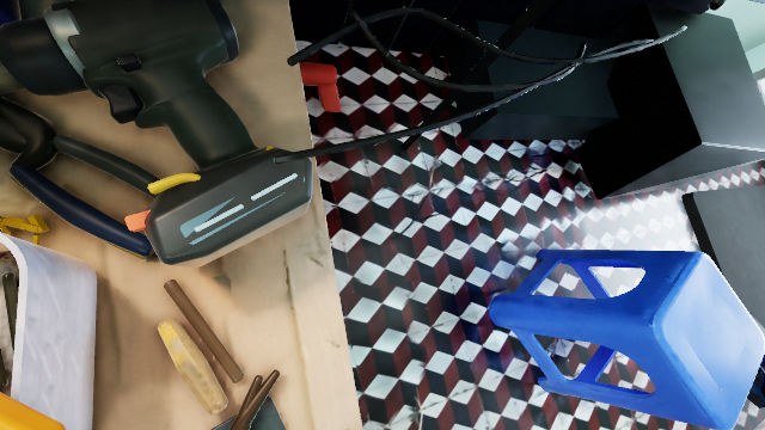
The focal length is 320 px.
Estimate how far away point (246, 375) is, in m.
0.246
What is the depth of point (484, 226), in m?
1.056
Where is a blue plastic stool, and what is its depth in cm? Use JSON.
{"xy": [691, 350], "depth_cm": 63.0}
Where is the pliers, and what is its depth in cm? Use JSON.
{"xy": [29, 133], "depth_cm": 22.3}
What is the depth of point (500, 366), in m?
0.966
